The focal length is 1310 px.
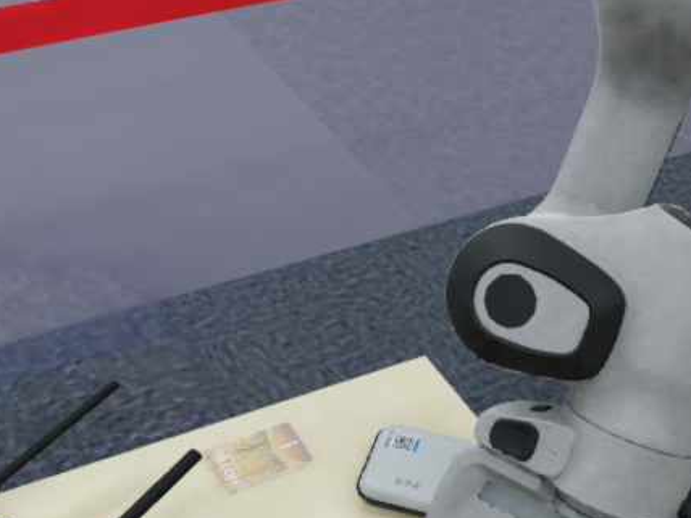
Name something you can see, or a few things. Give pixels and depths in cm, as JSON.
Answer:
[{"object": "brown card", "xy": [247, 454], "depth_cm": 113.7}]

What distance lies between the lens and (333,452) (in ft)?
3.76

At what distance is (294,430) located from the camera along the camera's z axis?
1.16 m

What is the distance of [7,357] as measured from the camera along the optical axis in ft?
7.62

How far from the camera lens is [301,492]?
1.11 m

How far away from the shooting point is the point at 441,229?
2.69 meters

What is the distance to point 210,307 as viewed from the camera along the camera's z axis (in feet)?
8.06

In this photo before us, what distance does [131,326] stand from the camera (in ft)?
7.88

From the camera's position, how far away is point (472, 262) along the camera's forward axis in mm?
776
